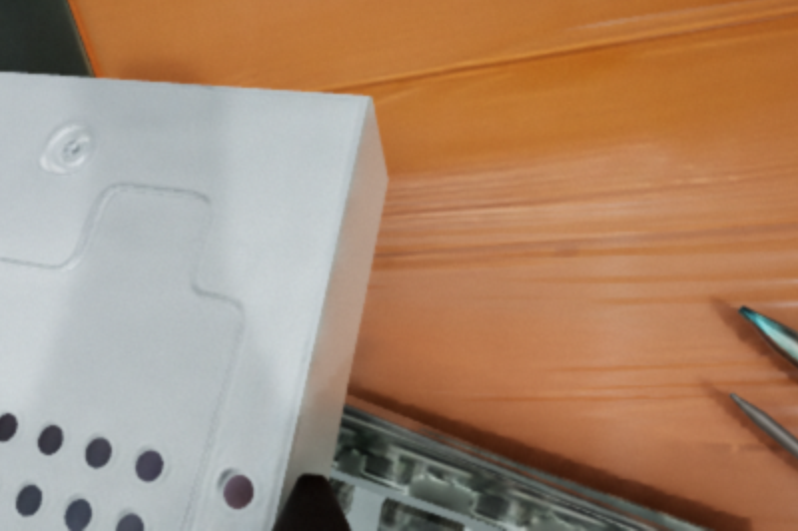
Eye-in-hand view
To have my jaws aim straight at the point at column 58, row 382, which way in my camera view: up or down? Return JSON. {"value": "up"}
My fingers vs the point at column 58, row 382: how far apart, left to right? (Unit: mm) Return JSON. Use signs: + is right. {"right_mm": -47}
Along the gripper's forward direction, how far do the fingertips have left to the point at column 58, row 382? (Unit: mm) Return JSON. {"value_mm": 12}
